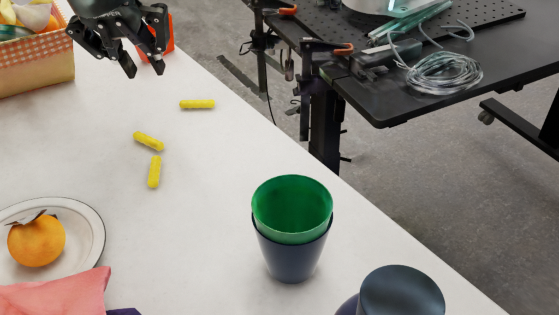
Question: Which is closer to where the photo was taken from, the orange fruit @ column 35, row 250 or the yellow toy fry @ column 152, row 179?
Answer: The orange fruit is closer.

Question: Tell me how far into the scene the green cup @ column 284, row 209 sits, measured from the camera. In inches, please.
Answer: 20.5 inches, roughly.

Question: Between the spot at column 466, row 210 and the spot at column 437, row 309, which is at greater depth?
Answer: The spot at column 466, row 210 is farther.

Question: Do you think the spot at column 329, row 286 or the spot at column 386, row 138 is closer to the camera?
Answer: It looks like the spot at column 329, row 286 is nearer.

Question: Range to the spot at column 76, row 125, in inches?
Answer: It's about 28.5 inches away.

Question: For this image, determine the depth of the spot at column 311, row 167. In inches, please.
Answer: Around 25.5 inches.

